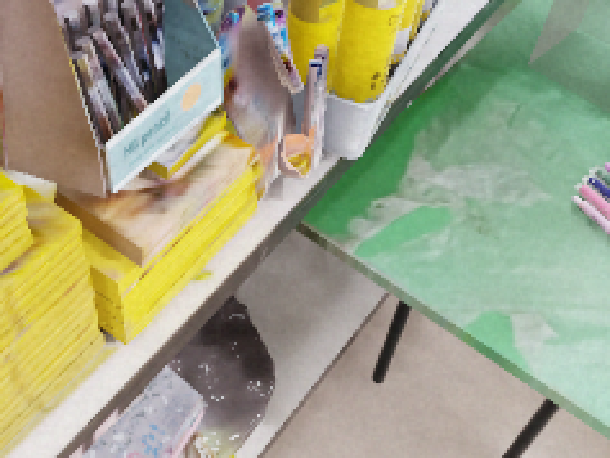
Prompt: Quick one: the spot at [366, 173] or the spot at [328, 147], which is farther out from the camera?
Response: spot at [366, 173]

Prompt: Depth reading at the clear plastic pen display stand located at [598, 32]? (Unit: inches)
Response: 41.3

Prompt: Is distance camera to the spot at [14, 29] smaller than 40 inches?
Response: yes

Prompt: the depth at the spot at [413, 330]? (Unit: inches)
Response: 57.5

